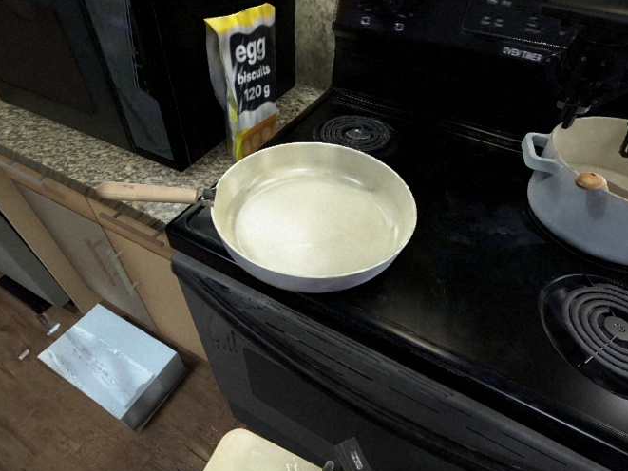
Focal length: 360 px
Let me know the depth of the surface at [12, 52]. 73.8 cm
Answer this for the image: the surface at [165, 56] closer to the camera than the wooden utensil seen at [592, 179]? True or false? false
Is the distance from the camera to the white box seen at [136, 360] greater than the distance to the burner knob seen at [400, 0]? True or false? true
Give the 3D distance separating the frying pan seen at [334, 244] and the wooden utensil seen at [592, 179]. 31.6 cm
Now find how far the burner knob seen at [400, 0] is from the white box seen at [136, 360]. 123.9 cm
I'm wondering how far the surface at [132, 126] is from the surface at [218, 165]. 17.9 cm
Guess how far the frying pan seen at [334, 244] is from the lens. 52.6 cm
